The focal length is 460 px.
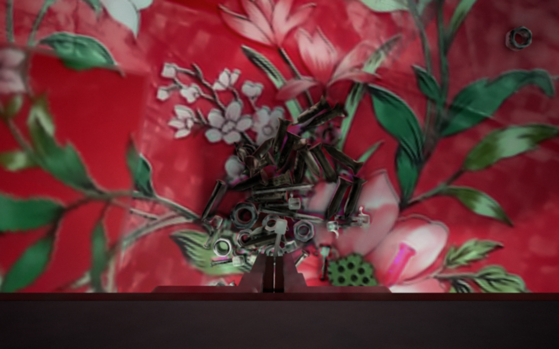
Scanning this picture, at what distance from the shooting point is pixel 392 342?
0.074m

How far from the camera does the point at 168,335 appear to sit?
7.6 cm

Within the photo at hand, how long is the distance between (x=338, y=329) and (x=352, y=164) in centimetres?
15.4

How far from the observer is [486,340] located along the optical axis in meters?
0.075

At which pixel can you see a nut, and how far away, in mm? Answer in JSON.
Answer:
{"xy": [234, 214], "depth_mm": 228}

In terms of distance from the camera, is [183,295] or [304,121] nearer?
[183,295]

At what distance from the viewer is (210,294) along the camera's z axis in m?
0.098

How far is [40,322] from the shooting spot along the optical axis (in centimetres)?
8.2

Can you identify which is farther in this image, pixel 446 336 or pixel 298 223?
pixel 298 223

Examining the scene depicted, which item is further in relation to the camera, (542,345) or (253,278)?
(253,278)

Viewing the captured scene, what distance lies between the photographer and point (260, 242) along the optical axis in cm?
22.6

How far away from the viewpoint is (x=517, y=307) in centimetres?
9.0

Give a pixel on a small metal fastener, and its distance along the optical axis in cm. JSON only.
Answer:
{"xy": [214, 221], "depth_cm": 23.0}

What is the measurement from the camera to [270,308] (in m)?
0.089

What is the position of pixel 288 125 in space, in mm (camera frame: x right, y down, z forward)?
(4, -24, 228)

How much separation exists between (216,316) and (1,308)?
43mm

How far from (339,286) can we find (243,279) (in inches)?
1.46

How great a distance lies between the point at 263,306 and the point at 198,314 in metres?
0.013

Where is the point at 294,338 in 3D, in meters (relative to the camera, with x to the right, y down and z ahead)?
(0.002, 0.027, 0.075)
